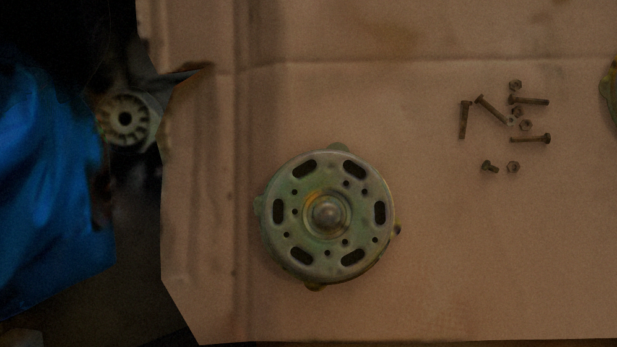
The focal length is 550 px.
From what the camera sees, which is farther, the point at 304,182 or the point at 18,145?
the point at 18,145

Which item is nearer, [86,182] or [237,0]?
[237,0]

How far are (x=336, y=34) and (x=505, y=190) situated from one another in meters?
0.14

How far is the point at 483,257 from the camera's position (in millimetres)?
336

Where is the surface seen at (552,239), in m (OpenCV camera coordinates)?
(0.149, 0.041, 0.336)

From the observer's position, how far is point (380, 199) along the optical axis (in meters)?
0.31

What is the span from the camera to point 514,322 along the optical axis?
1.088 feet

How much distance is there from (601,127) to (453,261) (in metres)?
0.12

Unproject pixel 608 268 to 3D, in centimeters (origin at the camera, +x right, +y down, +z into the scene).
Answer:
(18.3, 5.8, 33.3)

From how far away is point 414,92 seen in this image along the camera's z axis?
347 millimetres

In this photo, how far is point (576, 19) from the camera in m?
0.35

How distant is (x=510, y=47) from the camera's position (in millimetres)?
348

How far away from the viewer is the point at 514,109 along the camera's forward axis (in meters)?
0.34

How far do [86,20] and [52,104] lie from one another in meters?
0.13

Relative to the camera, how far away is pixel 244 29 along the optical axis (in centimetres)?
35.3

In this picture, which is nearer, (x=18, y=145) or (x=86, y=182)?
(x=18, y=145)

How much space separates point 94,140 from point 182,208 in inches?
17.91
